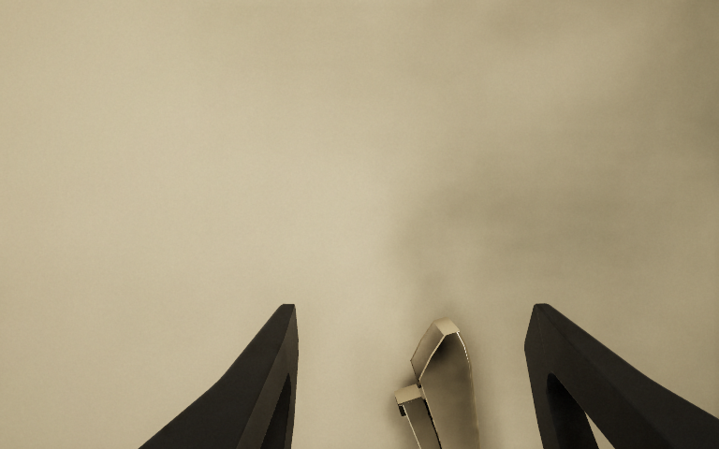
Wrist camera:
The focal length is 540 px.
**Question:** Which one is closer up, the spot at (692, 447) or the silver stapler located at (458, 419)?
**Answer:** the spot at (692, 447)

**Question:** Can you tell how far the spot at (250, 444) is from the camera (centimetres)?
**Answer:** roughly 7.6 cm

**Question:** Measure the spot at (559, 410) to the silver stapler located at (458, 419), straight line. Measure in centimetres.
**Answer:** roughly 5.8 cm

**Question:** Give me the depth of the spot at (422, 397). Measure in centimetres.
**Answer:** roughly 16.3 cm

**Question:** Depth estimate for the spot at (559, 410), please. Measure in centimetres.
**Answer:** roughly 10.7 cm

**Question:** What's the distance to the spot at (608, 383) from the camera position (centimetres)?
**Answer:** roughly 8.4 cm

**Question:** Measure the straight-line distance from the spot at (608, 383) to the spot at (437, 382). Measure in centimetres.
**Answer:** roughly 7.8 cm

